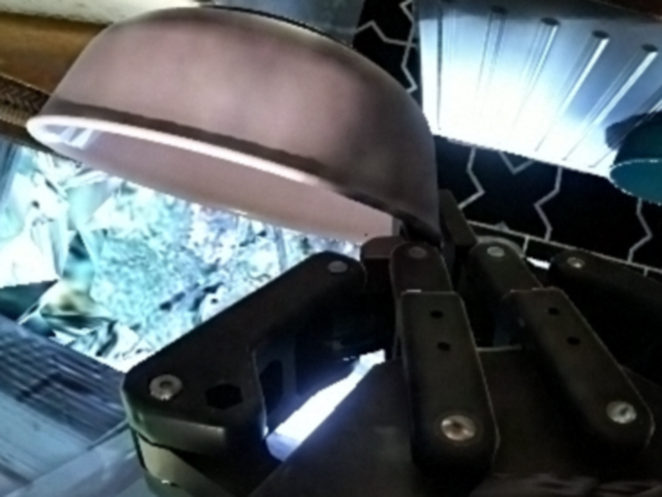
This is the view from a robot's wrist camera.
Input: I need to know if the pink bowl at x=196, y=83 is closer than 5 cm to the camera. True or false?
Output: False
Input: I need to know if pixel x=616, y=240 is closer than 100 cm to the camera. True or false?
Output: True
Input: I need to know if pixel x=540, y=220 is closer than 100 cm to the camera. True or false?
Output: True
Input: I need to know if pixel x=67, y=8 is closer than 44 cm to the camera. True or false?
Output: True
